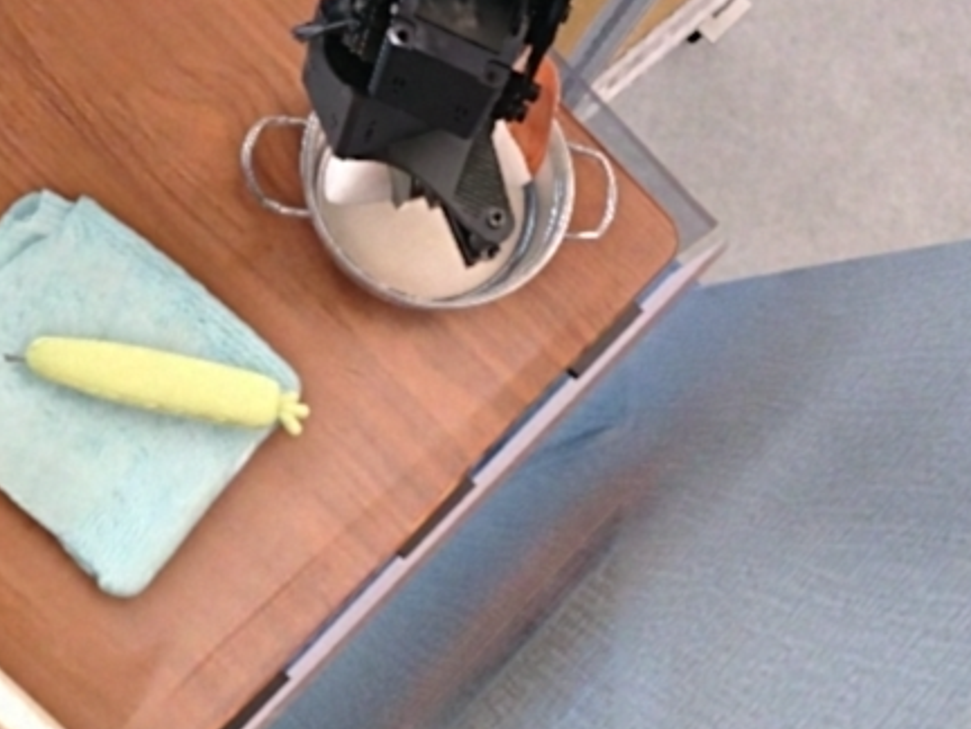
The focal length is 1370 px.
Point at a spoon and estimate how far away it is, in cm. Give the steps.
Location: (196, 379)
Endpoints: (27, 351), (307, 414)
Span in the image = sqrt((307 - 27)^2 + (414 - 351)^2) = 287 px
Actual span: about 9.6 cm
Depth = focal length * actual span / span in the image = 1370 * 9.6 / 287 = 45.8 cm
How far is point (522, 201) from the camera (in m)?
0.538
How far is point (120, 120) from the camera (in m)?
0.502
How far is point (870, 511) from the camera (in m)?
0.443
